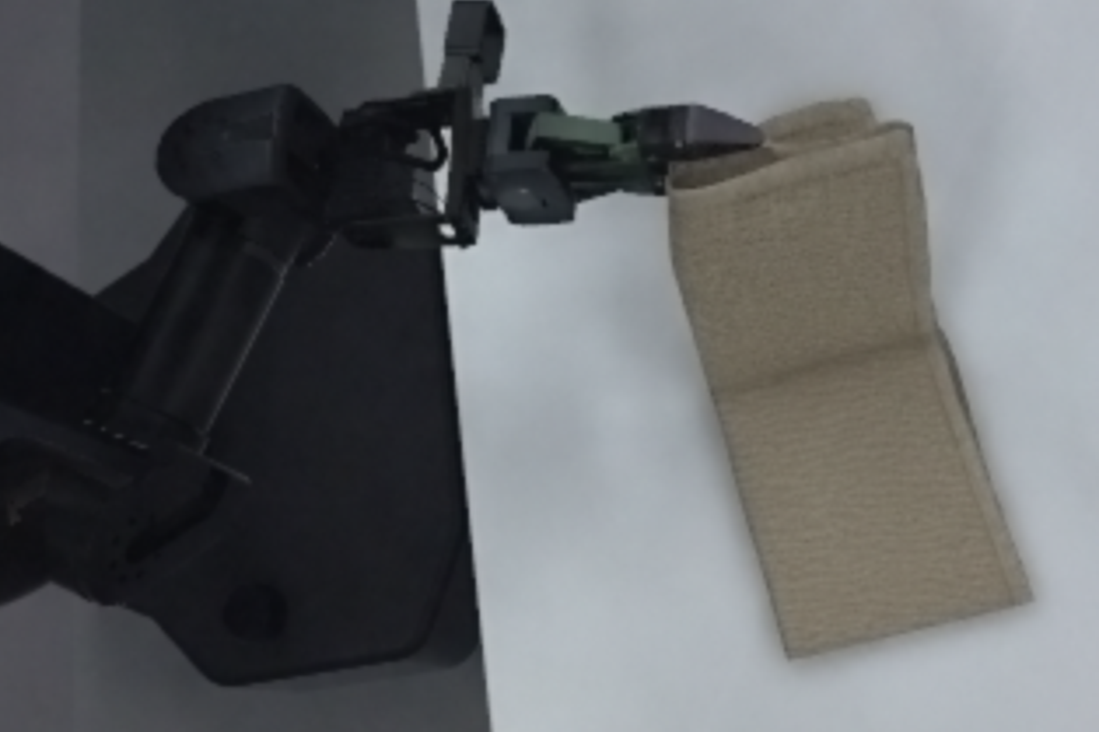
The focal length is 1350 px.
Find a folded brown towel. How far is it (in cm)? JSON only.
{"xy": [796, 302], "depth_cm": 91.9}
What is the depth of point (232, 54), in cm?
212.5
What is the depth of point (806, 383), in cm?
96.5
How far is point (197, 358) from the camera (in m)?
0.891
